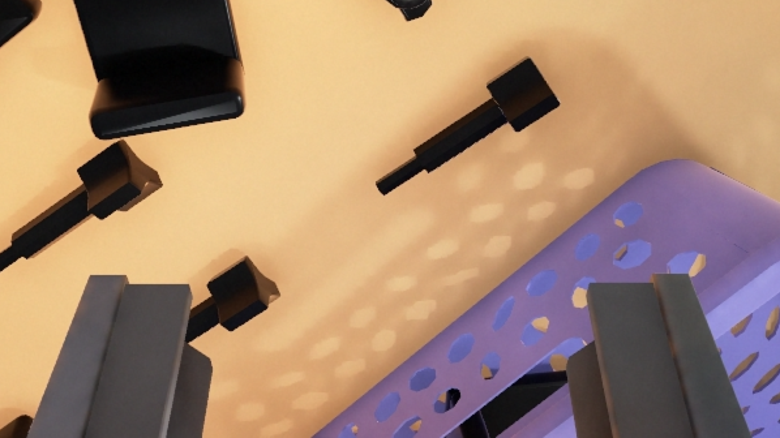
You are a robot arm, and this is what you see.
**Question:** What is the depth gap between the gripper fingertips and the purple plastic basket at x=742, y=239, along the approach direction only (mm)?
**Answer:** 45 mm

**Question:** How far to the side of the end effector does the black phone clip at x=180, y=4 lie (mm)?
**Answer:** 42 mm left

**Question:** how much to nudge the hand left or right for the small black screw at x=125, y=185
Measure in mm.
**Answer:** 55 mm left

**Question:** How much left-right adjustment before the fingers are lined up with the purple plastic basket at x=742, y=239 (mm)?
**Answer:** 71 mm right

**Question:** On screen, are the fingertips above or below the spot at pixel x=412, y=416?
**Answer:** Above

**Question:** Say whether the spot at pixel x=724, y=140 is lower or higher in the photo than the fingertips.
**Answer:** Higher

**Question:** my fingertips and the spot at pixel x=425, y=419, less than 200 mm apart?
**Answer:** Yes

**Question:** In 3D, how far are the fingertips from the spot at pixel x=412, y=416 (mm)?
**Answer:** 111 mm

